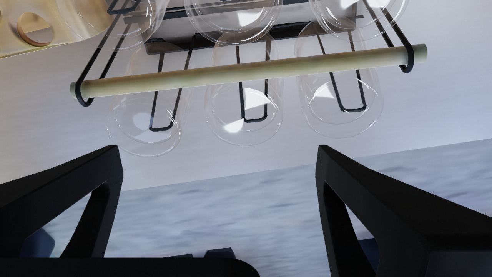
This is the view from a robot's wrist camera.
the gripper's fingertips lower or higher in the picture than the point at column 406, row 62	Lower
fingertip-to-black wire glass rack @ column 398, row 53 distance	17.3 cm
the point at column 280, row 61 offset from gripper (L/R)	Right by 3.4 cm
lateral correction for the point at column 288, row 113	Right
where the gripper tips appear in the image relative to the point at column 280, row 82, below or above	Below
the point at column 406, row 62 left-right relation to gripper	Right
